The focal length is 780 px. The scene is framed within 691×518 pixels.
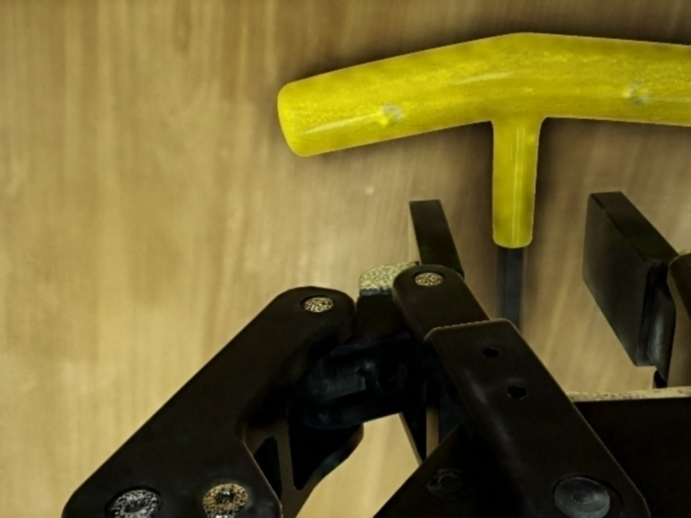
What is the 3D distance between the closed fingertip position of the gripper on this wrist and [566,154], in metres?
0.027

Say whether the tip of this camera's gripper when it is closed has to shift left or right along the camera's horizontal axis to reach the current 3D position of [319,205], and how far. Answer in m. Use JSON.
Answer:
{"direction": "left", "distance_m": 0.044}

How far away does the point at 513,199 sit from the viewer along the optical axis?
17.6 centimetres

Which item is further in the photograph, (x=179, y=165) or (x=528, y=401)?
(x=179, y=165)

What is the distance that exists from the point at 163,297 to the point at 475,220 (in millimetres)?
83

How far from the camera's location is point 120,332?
0.682 ft

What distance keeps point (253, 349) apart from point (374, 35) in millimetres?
90

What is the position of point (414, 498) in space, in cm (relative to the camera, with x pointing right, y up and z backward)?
(0.8, -2.7, -8.7)

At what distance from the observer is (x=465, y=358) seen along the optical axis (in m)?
0.098

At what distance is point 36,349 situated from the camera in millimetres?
210

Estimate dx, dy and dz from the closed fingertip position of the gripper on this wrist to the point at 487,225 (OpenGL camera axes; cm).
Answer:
(-0.2, 0.3, -1.9)

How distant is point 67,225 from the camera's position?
0.194 metres

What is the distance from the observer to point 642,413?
98 millimetres

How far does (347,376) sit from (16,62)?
0.110 metres

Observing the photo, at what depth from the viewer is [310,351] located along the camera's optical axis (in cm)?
11.3

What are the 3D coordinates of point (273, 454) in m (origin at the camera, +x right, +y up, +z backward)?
(-0.010, -0.027, -0.108)

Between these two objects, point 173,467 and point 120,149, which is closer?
point 173,467

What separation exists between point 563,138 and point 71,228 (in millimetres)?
122

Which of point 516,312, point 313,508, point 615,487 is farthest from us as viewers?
point 313,508

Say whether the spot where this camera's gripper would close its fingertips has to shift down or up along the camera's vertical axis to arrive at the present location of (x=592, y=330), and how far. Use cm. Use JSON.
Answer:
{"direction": "down", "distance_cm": 2.4}

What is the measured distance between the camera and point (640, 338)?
5.63 inches

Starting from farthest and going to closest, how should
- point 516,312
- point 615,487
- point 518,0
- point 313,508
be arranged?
point 313,508 > point 516,312 > point 518,0 > point 615,487

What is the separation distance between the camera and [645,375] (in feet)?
0.697

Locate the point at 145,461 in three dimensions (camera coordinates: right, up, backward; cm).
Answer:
(-2.3, -2.4, -9.1)

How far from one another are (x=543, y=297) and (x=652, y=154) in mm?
44

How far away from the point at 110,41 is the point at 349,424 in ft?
0.339
